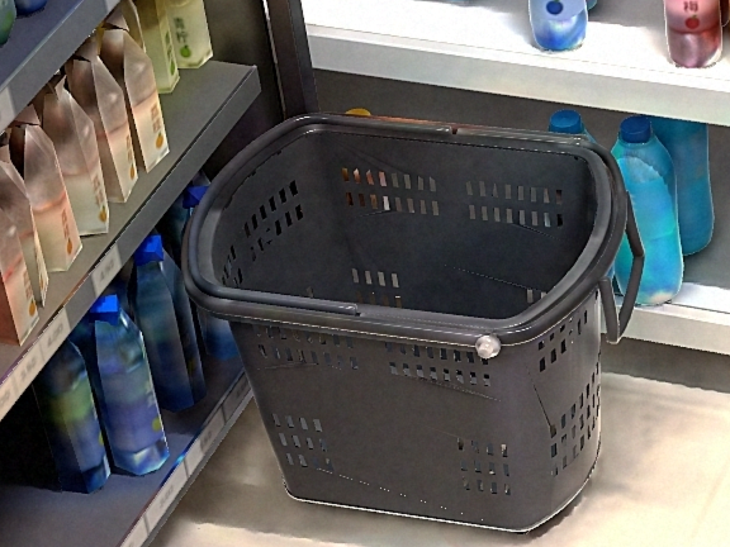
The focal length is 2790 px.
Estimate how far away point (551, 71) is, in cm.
330.1
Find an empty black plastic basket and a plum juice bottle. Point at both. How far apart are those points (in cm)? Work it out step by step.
Empty black plastic basket: pixel (374, 407), depth ≈ 325.1 cm
Plum juice bottle: pixel (686, 3), depth ≈ 319.7 cm
Offset across the image ≈ 58.8 cm
Depth offset = 325.1 − 319.7 = 5.4 cm
Total distance = √(offset across the image² + depth offset²) = √(58.8² + 5.4²) = 59.0 cm
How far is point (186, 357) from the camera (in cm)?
333.3
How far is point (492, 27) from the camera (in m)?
3.38
